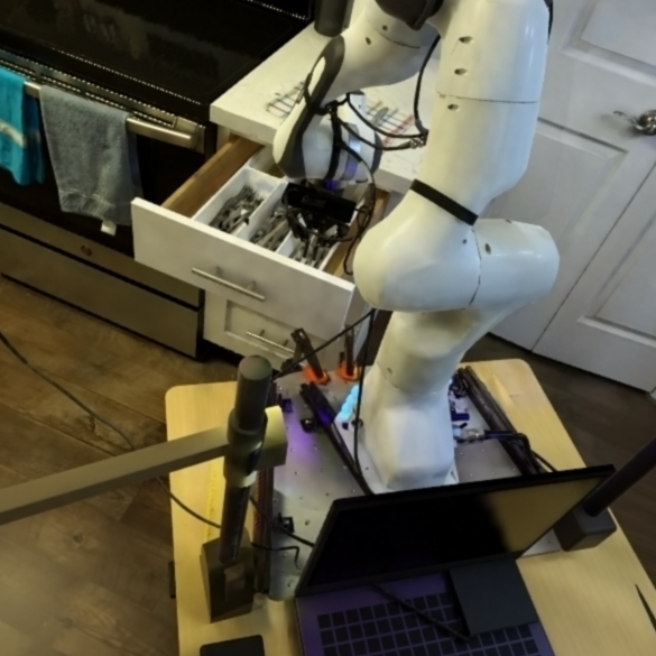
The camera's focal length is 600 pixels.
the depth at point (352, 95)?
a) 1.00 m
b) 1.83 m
a

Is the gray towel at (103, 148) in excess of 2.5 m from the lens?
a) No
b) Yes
a

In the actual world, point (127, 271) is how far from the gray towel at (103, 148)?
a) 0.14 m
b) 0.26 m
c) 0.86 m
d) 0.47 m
d

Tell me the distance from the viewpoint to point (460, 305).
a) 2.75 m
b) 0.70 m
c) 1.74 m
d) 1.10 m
b

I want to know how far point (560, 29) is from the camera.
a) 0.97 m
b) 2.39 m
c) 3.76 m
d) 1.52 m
d

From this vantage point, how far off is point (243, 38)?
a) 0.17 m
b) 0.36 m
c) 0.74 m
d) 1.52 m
d

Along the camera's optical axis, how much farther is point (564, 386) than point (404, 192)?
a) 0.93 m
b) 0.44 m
a

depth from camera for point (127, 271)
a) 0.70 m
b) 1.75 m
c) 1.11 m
b

